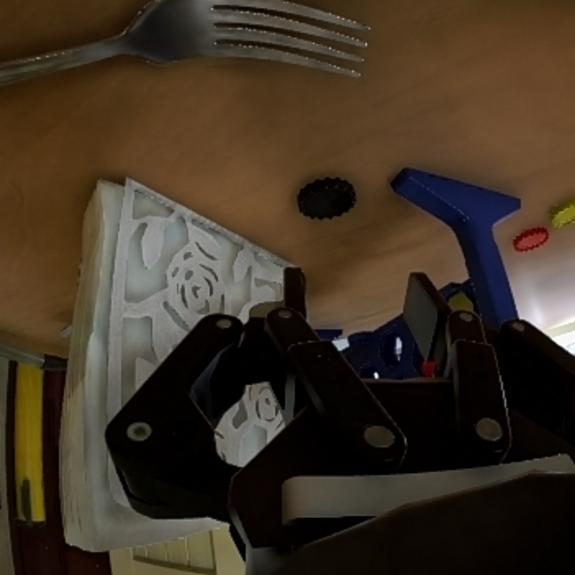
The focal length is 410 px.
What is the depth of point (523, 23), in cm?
11.6
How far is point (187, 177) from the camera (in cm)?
18.8
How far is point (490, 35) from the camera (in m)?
0.12
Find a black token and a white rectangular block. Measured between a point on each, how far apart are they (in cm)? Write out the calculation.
Black token: pixel (320, 205), depth: about 21.7 cm
White rectangular block: pixel (162, 338), depth: about 17.4 cm
Difference across the image: about 9.9 cm
Depth difference = 21.7 - 17.4 = 4.3 cm
Total distance = sqrt(difference across the image^2 + depth difference^2) = sqrt(9.9^2 + 4.3^2) = 10.8 cm
